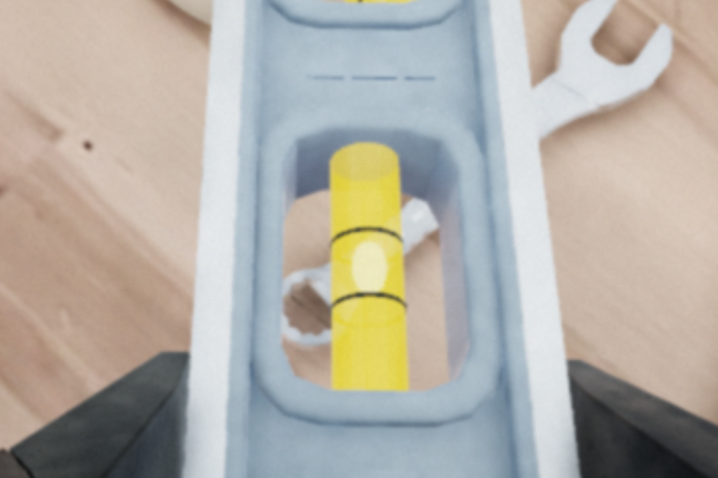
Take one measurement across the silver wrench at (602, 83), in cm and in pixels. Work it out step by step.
Physical size ≈ 2.2 cm
Edges: (555, 56), (630, 99)
Size in the image = sqrt((630 - 555)^2 + (99 - 56)^2) = 86 px
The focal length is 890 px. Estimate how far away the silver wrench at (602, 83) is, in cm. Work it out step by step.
Distance from the camera = focal length * physical size / size in the image = 890 * 2.2 / 86 = 22.8 cm
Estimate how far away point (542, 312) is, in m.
0.101
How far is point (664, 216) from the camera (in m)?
0.228
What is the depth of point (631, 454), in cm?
8.5
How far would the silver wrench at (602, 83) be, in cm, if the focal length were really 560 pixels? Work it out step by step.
Distance from the camera = focal length * physical size / size in the image = 560 * 2.2 / 86 = 14.3 cm
